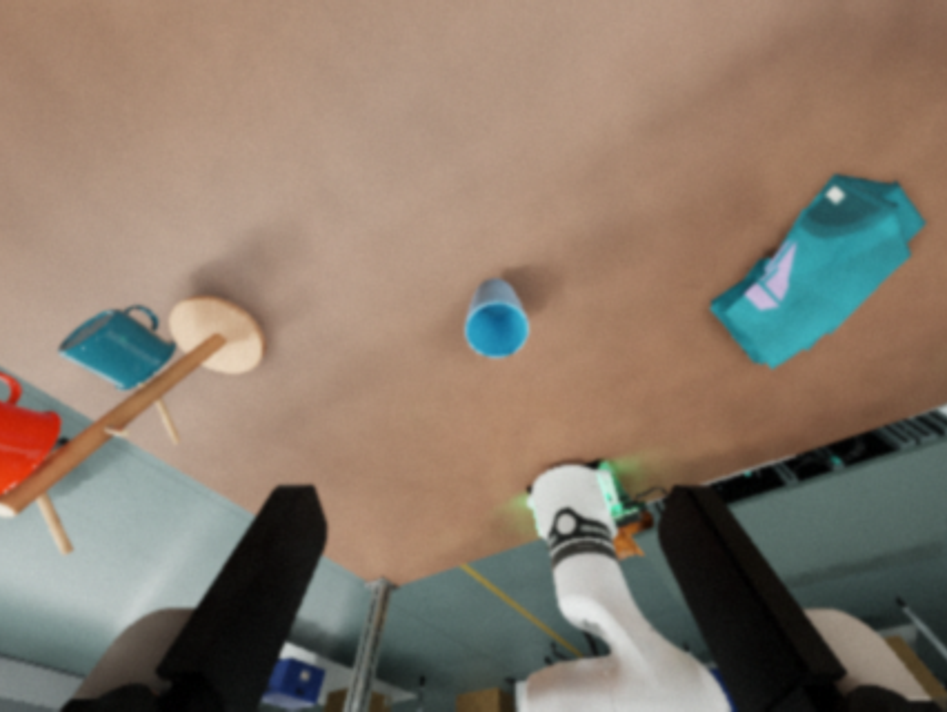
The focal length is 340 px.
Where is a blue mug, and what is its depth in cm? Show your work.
Pixel: (105, 345)
Edges: (93, 315), (143, 382)
Apparent size = √((143 - 93)² + (382 - 315)²) = 84 px
Real size ≈ 9.6 cm
Depth = focal length · real size / apparent size = 340 · 9.6 / 84 = 38.9 cm
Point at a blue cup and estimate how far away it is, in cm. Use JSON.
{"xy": [496, 310], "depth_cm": 51.7}
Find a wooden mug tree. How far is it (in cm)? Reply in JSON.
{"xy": [203, 332], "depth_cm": 52.7}
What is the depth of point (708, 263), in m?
0.48
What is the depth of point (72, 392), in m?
0.61
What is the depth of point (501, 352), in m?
0.45
